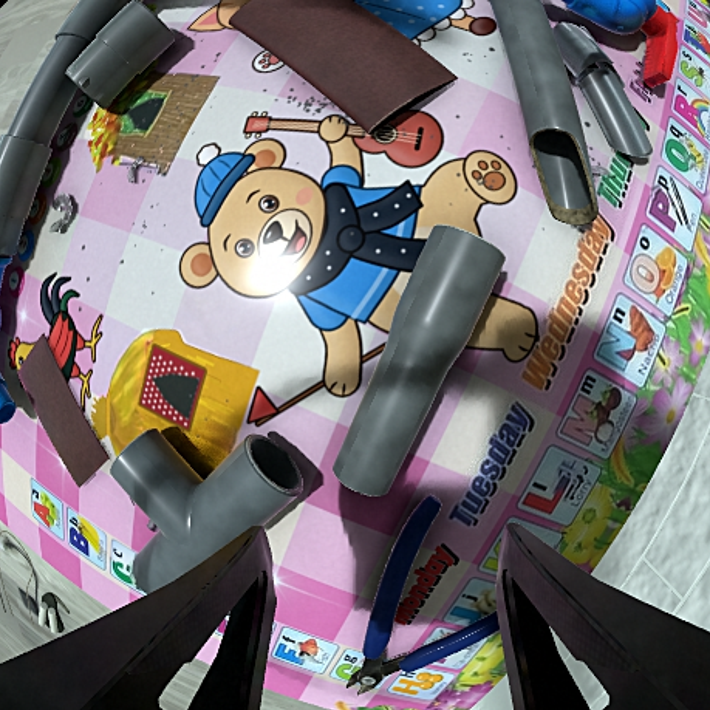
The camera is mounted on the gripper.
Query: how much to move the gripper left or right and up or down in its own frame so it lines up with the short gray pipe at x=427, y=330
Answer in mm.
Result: right: 14mm, then up: 48mm
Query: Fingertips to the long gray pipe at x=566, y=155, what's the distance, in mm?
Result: 149mm
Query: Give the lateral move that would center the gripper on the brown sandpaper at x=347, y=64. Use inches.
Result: left: 0.5in
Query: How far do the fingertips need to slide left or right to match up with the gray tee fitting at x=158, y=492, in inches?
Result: left: 3.2in
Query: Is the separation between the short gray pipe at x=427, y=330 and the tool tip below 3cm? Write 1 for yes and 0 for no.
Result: 0
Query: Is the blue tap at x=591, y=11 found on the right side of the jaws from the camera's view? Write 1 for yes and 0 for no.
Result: 1
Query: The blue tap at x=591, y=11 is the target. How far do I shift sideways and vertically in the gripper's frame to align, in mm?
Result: right: 88mm, then up: 188mm
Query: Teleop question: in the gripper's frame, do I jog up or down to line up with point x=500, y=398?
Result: up
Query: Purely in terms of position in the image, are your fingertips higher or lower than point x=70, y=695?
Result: higher
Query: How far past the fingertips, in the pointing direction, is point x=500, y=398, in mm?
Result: 54mm
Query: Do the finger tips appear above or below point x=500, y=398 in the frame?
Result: below
